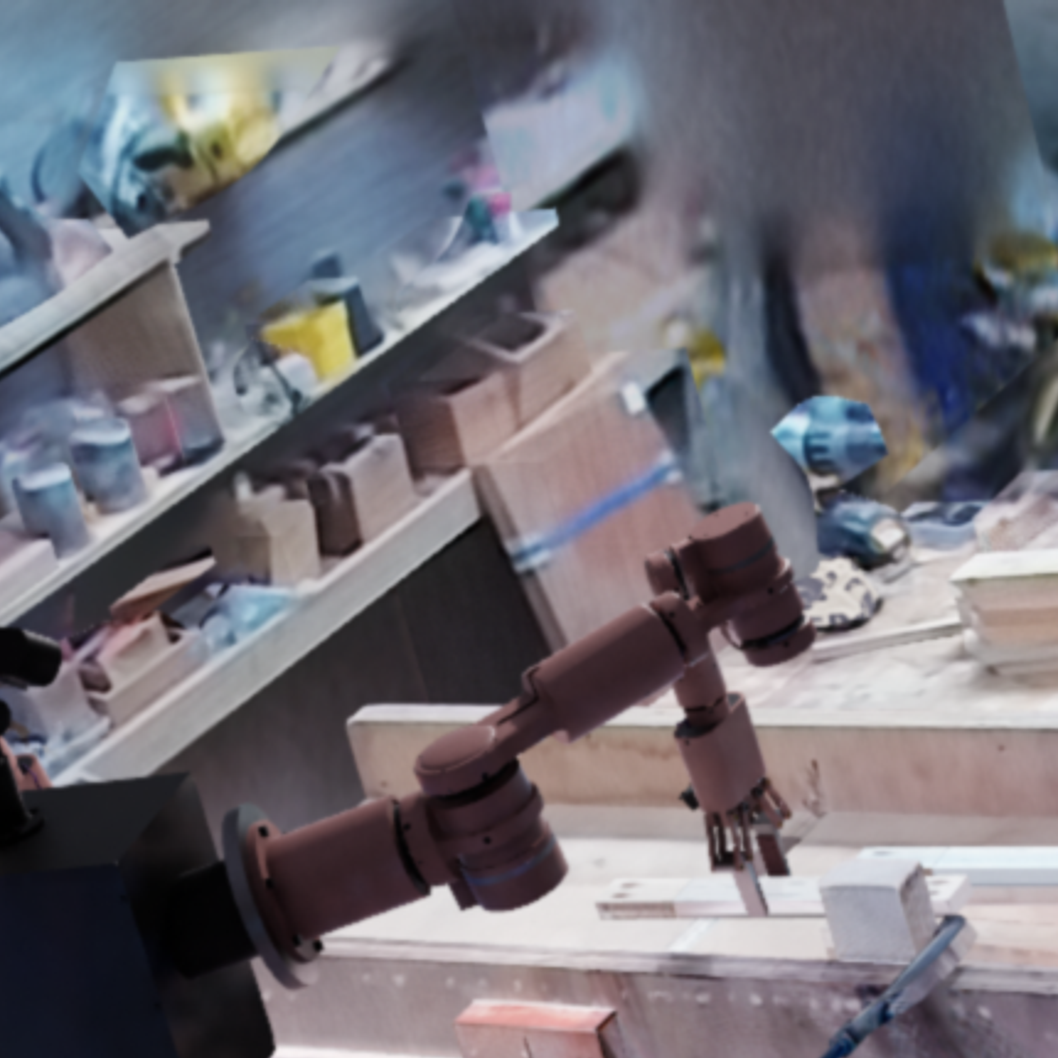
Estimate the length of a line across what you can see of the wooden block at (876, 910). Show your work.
Physical size ≈ 9.8 cm
Opposite edges: (824, 910), (934, 910)
Size in pixels = 934 - 824 = 110 px
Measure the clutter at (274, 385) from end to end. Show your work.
Physical size ≈ 10.6 cm
Opposite edges: (243, 354), (299, 410)
Size in pixels = √((299 - 243)² + (410 - 354)²) = 79 px
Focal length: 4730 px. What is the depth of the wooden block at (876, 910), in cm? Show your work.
Depth = focal length × physical size / size in pixels = 4730 × 9.8 / 110 = 421.4 cm
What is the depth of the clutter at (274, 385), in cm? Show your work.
Depth = focal length × physical size / size in pixels = 4730 × 10.6 / 79 = 634.7 cm
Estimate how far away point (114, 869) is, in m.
4.019
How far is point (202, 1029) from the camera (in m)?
4.123
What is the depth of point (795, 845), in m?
4.750
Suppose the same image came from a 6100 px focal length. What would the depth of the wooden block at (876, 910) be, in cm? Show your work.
Depth = focal length × physical size / size in pixels = 6100 × 9.8 / 110 = 543.5 cm
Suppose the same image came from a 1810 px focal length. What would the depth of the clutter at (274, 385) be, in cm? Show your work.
Depth = focal length × physical size / size in pixels = 1810 × 10.6 / 79 = 242.9 cm
